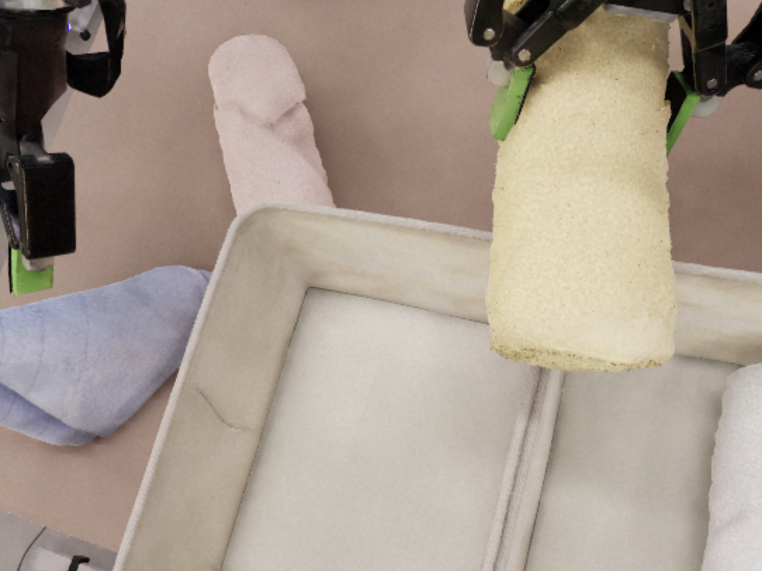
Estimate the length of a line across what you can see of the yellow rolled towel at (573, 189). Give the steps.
Real span ≈ 7.6 cm
Edge pixels: (492, 192), (666, 187)
Apparent span = √((666 - 492)² + (192 - 187)²) = 174 px
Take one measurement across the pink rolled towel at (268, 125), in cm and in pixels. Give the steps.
Real span ≈ 8.3 cm
Edge pixels: (219, 139), (309, 115)
Apparent span = √((309 - 219)² + (139 - 115)²) = 93 px
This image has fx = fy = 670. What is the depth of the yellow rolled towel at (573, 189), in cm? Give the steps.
Depth = focal length · real span / apparent span = 670 · 7.6 / 174 = 29.3 cm
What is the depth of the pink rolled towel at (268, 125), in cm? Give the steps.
Depth = focal length · real span / apparent span = 670 · 8.3 / 93 = 59.8 cm
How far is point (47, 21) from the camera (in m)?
0.342
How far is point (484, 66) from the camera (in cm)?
61.9
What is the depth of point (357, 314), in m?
0.572
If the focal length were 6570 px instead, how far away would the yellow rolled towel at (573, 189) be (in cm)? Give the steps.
Depth = focal length · real span / apparent span = 6570 · 7.6 / 174 = 287.0 cm
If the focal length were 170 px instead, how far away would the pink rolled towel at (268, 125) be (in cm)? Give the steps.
Depth = focal length · real span / apparent span = 170 · 8.3 / 93 = 15.2 cm
